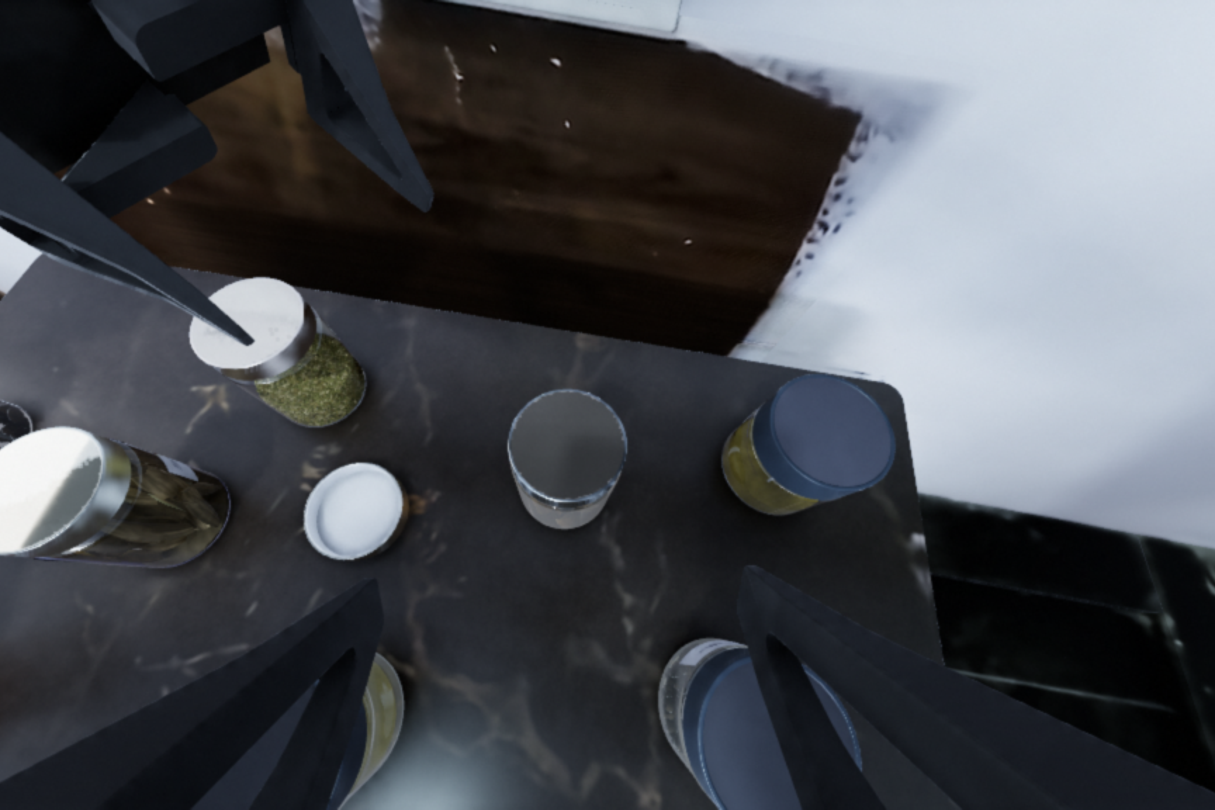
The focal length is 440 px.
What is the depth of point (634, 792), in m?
0.30
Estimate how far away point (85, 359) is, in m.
0.42
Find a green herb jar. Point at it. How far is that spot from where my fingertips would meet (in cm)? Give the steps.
Where the fingertips would meet: at (560, 594), depth ≈ 10.7 cm
Green herb jar: at (326, 397), depth ≈ 36.7 cm
Ahead = object depth − fingertip depth = 36.7 − 10.7 = 26.0 cm
Right of the fingertips ≈ -20.1 cm
Down from the fingertips ≈ -5.3 cm
Distance = √(ahead² + right² + down²) = √(26.0² + (-20.1)² + (-5.3)²) = 33.3 cm
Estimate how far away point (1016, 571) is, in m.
1.04
